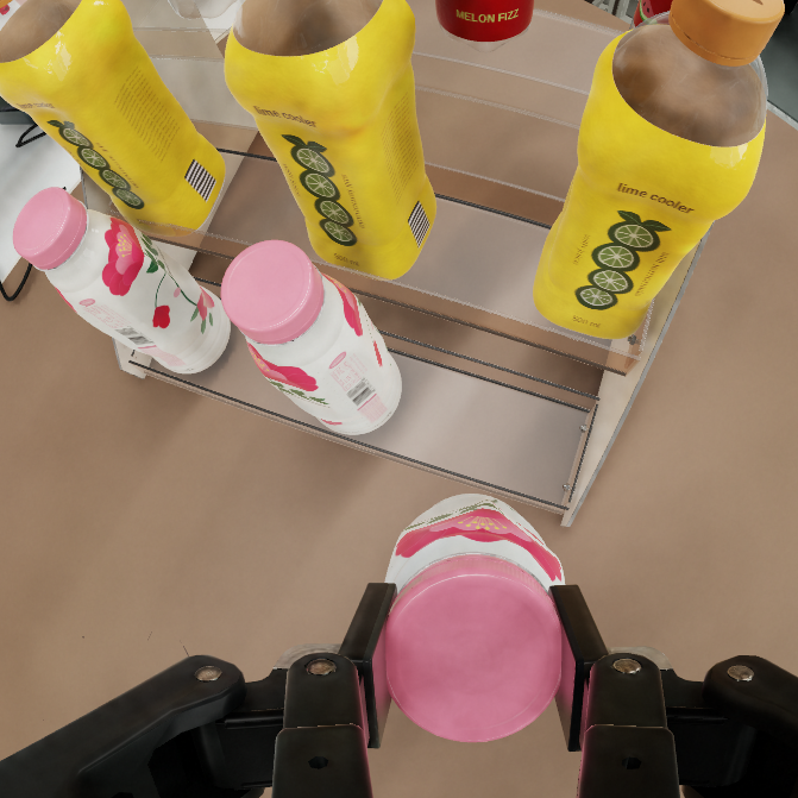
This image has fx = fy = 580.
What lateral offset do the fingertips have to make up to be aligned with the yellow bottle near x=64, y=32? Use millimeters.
168 left
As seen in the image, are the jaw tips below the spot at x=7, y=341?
yes
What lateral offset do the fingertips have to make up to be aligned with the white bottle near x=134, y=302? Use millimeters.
191 left
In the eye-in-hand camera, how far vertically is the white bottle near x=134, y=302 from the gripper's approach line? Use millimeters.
92 up
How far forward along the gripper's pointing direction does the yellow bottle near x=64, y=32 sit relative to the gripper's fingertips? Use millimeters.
54
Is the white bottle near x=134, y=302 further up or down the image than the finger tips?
up
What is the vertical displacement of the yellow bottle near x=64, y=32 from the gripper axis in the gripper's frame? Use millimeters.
202 up
